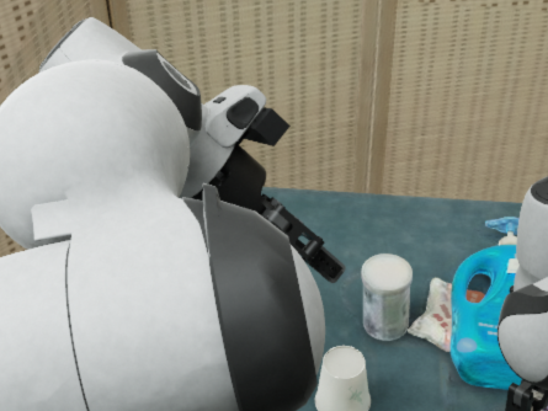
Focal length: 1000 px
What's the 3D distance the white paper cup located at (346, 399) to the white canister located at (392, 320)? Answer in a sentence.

It's about 0.15 metres.

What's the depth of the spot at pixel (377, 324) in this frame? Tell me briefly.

1.33 metres or so.

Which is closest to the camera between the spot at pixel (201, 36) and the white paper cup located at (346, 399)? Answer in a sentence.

The white paper cup located at (346, 399) is nearer the lens.

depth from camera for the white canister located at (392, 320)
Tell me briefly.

Close to 1.32 metres.

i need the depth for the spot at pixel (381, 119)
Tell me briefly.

About 2.08 metres.

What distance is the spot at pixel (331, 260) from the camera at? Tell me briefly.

Roughly 0.97 metres from the viewpoint.

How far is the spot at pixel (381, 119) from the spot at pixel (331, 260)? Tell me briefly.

Looks like 1.15 metres.

